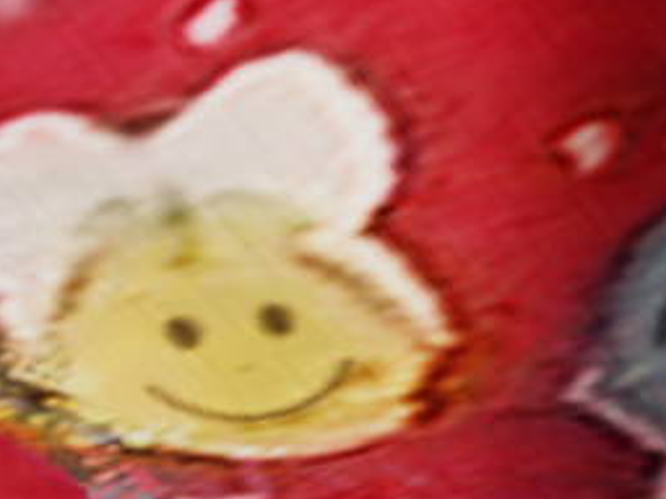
The scene depth at the surface at (11, 300) is 18.9 cm.
The image puts the surface at (438, 450) at a depth of 18.3 cm.
The camera sees the surface at (568, 152) at a depth of 16.4 cm.
Measured from the camera, the surface at (323, 141) is 17.0 cm away.
The surface at (362, 367) lies at roughly 17.9 cm from the camera.
